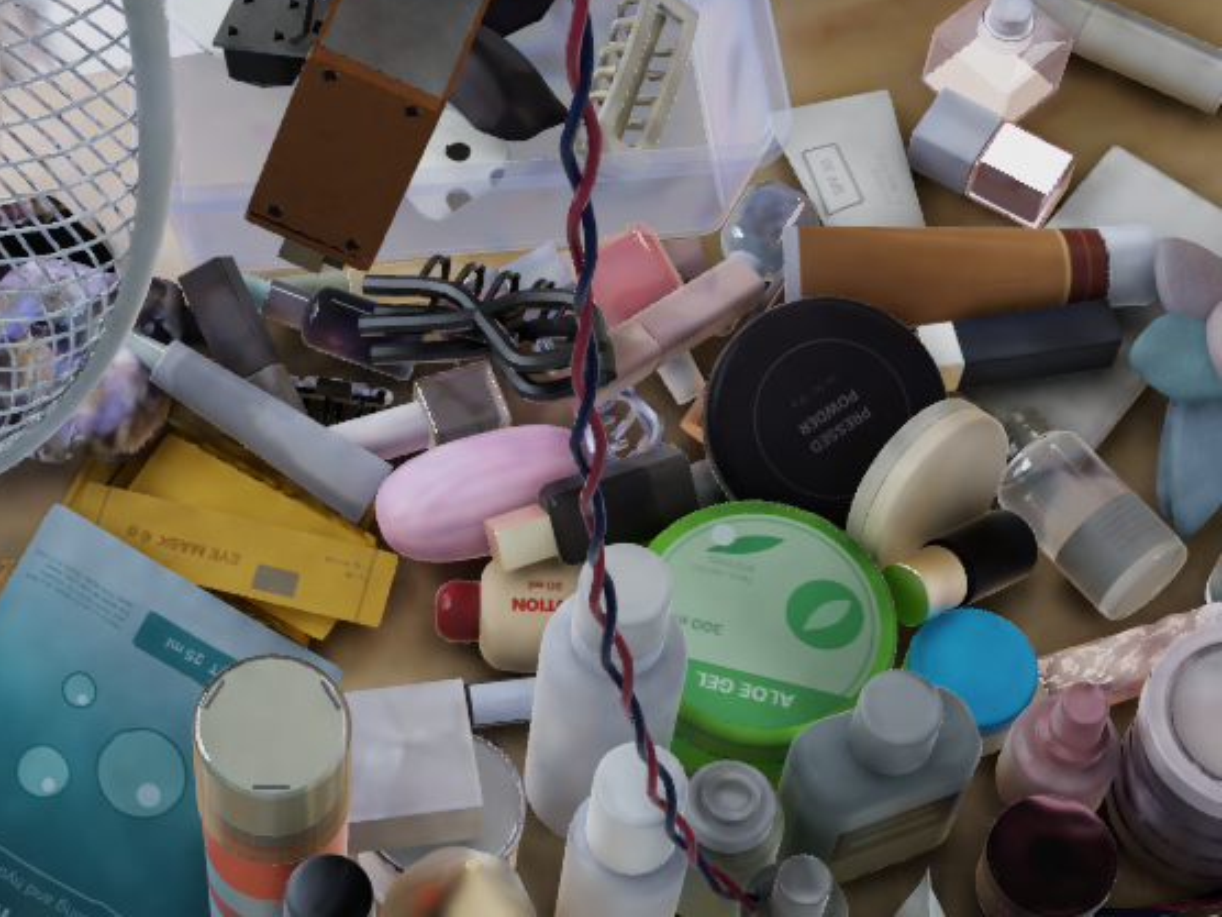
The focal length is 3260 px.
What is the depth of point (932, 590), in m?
1.175
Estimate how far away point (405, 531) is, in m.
1.206
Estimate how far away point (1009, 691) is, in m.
1.172
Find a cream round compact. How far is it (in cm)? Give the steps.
Location: (935, 491)
Endpoints: (859, 545), (998, 422)
Size in the image = sqrt((998 - 859)^2 + (545 - 422)^2) = 186 px
Physical size ≈ 6.9 cm
Distance from the camera = focal length * physical size / size in the image = 3260 * 6.9 / 186 = 120.9 cm
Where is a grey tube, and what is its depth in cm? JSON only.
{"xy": [220, 394], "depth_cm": 121.7}
